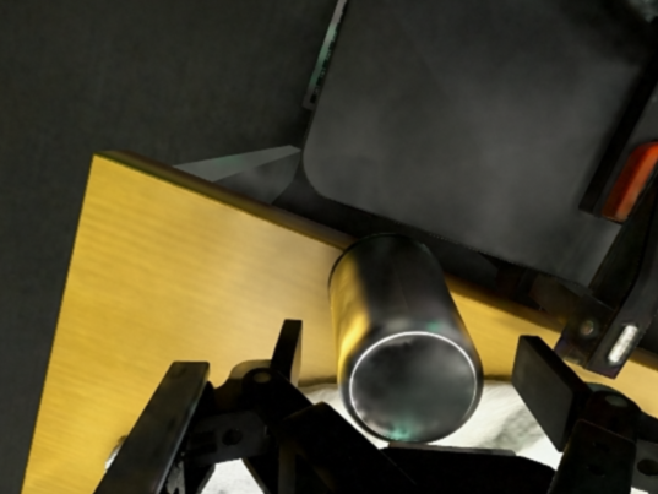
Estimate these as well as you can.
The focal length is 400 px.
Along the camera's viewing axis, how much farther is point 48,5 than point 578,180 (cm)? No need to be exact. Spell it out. sixty-six centimetres
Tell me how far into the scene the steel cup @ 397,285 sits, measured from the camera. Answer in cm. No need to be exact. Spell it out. sixteen centimetres
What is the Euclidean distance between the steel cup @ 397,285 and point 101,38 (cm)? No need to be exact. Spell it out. one hundred centimetres
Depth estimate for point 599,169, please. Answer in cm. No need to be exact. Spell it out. twenty centimetres
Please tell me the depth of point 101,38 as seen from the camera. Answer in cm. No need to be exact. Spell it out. eighty-eight centimetres
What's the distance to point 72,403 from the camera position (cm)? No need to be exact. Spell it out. twenty-five centimetres
